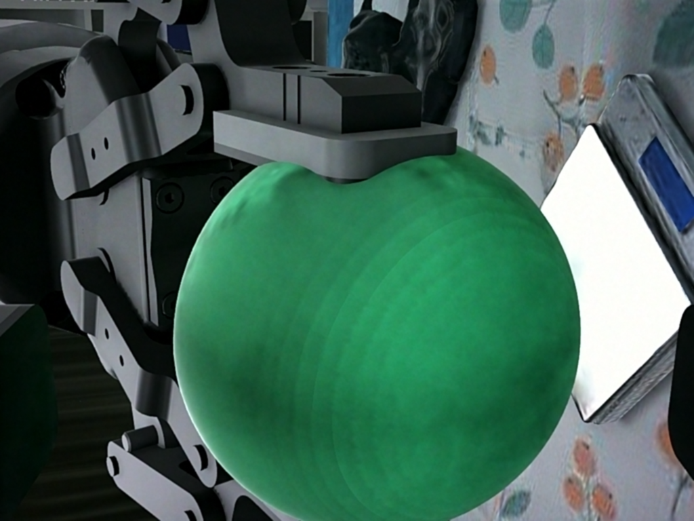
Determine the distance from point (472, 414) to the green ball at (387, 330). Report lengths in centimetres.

1.6

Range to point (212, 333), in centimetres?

11.0

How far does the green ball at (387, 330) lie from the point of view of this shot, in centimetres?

10.1

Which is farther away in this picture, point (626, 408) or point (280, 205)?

point (626, 408)

